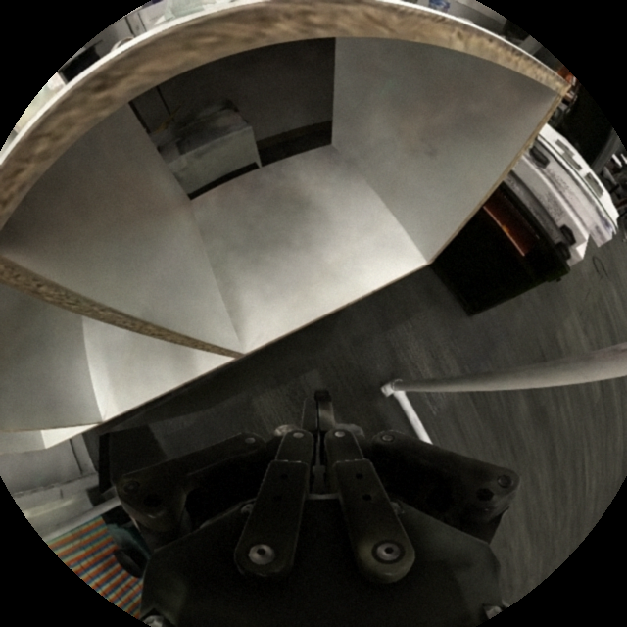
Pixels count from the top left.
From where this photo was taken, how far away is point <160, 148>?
629 millimetres from the camera.
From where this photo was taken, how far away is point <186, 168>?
656 millimetres from the camera.
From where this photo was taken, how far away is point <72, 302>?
65 millimetres from the camera.
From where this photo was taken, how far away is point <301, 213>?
350 millimetres from the camera.
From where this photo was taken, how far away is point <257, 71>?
662 millimetres from the camera.
